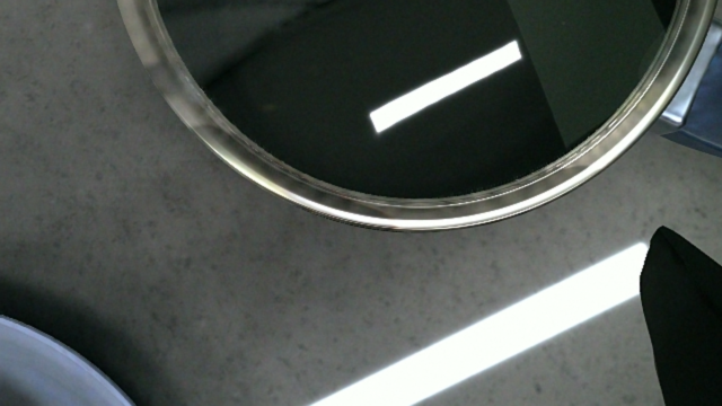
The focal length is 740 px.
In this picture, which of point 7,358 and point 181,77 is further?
point 7,358

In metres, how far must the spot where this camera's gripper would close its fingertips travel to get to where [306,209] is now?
0.107

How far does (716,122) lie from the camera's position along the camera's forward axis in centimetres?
21.5

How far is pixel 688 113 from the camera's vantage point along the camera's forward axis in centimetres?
21.8

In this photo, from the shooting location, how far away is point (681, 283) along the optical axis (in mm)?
85

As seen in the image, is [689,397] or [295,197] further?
[295,197]

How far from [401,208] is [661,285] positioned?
119 mm

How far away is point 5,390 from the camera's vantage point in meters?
0.285

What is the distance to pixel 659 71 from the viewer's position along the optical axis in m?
0.206

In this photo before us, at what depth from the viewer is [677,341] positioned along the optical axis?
0.086 meters

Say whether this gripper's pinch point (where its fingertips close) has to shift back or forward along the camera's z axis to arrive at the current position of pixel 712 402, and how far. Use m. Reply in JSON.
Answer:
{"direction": "back", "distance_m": 0.018}

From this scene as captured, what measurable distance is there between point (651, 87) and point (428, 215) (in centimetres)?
7.2

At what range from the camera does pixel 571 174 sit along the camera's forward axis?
20.3cm

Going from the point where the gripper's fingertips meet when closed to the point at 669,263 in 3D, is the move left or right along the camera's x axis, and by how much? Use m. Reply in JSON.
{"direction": "right", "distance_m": 0.042}

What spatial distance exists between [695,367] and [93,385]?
239mm

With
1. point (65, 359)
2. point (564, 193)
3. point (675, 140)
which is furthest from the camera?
point (65, 359)

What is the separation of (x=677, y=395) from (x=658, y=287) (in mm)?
13

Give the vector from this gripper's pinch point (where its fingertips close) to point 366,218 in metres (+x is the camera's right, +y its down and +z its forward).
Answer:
(0.007, -0.004, 0.105)

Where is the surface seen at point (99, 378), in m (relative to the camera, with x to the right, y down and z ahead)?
(-0.093, 0.063, 0.263)

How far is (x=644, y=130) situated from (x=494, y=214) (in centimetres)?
4.7

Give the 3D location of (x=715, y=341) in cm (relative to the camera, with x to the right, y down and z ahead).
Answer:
(3.8, 1.5, 7.8)

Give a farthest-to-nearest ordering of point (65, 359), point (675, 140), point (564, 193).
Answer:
point (65, 359) → point (675, 140) → point (564, 193)

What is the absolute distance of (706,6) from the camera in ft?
0.664

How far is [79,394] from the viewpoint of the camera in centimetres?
28.1

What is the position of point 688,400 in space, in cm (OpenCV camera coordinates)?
(3.8, 2.3, 8.5)

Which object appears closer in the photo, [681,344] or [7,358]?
[681,344]
